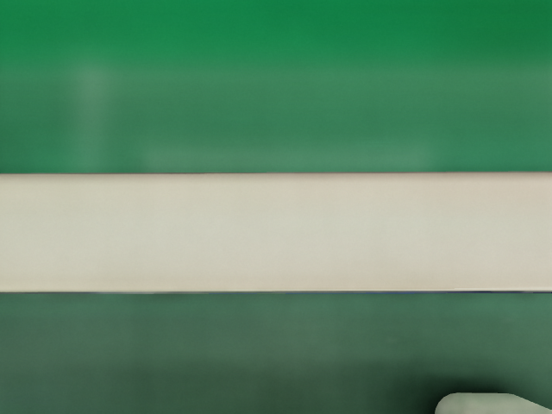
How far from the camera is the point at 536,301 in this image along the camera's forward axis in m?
0.177

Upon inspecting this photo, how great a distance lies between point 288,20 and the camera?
0.193m

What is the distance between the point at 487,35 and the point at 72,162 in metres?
0.145

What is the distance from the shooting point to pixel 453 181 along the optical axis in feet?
0.587

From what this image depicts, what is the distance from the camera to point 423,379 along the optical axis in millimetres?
174

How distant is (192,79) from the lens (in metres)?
0.189

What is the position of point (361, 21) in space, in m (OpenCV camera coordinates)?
(0.029, -0.064, 0.192)

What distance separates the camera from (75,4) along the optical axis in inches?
7.63

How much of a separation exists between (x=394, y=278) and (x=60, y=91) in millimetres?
125

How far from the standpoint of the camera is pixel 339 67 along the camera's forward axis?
19.0 centimetres

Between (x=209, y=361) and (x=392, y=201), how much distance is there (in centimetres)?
7.6

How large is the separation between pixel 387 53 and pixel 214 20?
0.197 ft

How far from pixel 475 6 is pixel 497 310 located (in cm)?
10.3

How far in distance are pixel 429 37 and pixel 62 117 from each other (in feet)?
0.415

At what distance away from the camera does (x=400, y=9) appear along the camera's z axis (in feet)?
0.634

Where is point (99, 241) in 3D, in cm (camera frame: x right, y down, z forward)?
(-5.5, 1.1, 17.6)

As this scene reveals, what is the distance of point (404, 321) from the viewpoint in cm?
17.6

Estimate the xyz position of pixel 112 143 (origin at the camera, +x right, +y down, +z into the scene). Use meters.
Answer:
(-0.054, -0.021, 0.186)
